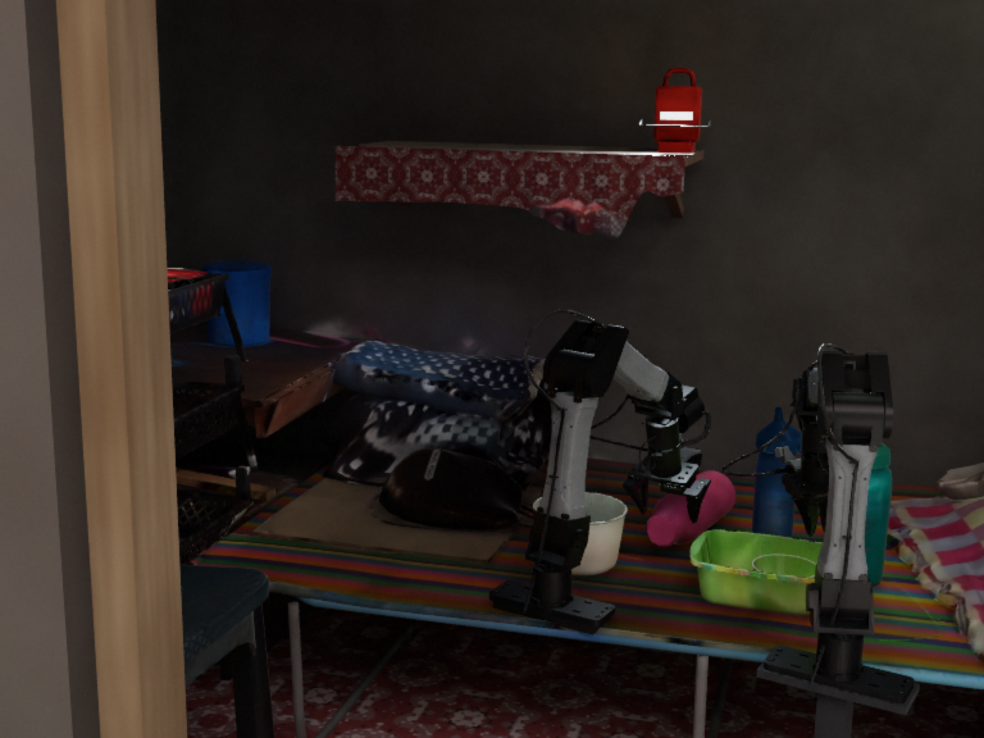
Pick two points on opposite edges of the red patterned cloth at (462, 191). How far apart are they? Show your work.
Physical size ≈ 63.0 cm
Edge pixels: (335, 188), (637, 197)
Size in pixels = √((637 - 335)² + (197 - 188)²) = 302 px
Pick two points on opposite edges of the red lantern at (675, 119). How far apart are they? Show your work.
Physical size ≈ 14.8 cm
Edge pixels: (657, 150), (696, 85)
Size in pixels = √((696 - 657)² + (150 - 85)²) = 76 px
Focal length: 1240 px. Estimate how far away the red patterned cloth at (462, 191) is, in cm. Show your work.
Depth = focal length × physical size / size in pixels = 1240 × 63.0 / 302 = 258.7 cm
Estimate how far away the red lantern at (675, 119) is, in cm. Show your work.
Depth = focal length × physical size / size in pixels = 1240 × 14.8 / 76 = 241.5 cm
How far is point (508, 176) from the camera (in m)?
2.476
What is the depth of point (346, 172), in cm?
257.0
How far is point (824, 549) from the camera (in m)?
1.747
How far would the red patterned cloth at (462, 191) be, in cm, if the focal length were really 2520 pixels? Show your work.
Depth = focal length × physical size / size in pixels = 2520 × 63.0 / 302 = 525.7 cm
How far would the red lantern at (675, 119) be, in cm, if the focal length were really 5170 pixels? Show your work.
Depth = focal length × physical size / size in pixels = 5170 × 14.8 / 76 = 1006.8 cm
